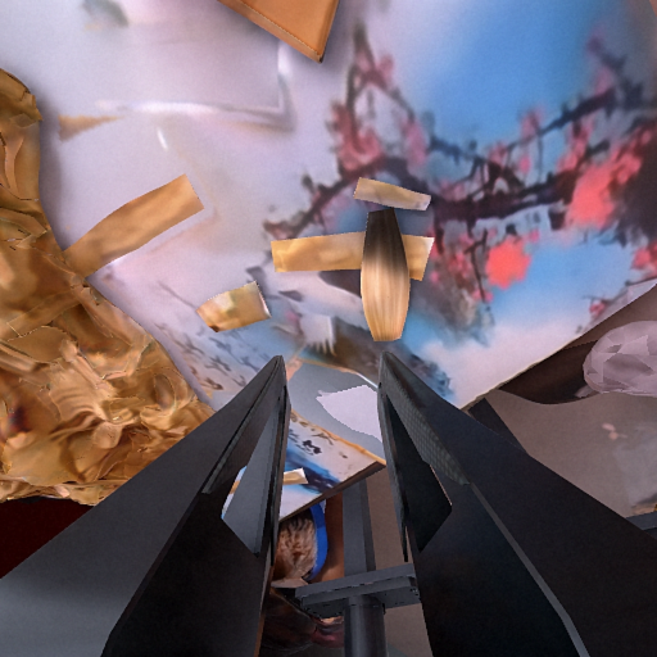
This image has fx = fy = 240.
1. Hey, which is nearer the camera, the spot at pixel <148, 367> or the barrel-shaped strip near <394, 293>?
The barrel-shaped strip near <394, 293>.
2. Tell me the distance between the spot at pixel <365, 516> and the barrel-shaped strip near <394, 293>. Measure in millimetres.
510 mm.
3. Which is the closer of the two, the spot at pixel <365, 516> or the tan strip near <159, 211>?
The tan strip near <159, 211>.
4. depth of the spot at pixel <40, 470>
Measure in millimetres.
189 mm.
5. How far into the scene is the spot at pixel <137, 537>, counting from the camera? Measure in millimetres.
34 mm.
